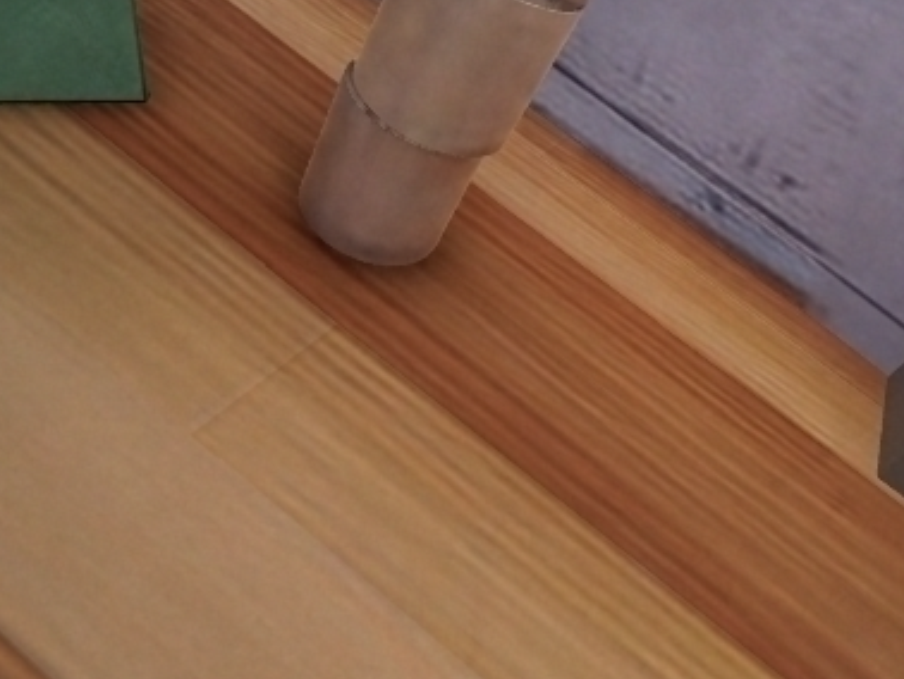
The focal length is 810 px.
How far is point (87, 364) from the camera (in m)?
0.109
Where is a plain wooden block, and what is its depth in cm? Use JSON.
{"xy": [398, 216], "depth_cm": 14.0}
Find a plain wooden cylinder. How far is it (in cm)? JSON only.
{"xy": [484, 56], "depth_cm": 12.0}
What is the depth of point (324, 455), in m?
0.115
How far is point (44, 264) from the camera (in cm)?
11.7
